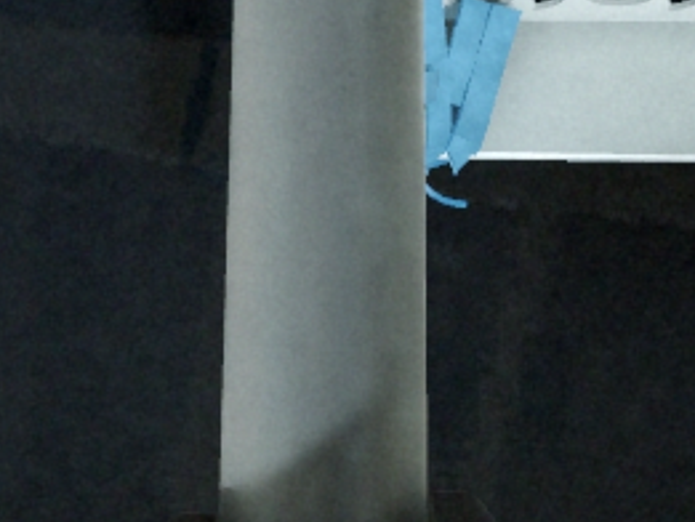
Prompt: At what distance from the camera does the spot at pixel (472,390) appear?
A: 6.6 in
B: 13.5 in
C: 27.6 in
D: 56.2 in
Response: B

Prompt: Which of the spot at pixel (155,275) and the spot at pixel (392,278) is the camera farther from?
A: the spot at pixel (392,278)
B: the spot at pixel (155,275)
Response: B

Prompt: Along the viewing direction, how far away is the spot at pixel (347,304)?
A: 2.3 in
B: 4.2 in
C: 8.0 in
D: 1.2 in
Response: B

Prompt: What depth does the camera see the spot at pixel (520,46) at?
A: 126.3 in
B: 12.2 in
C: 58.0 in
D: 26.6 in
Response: B

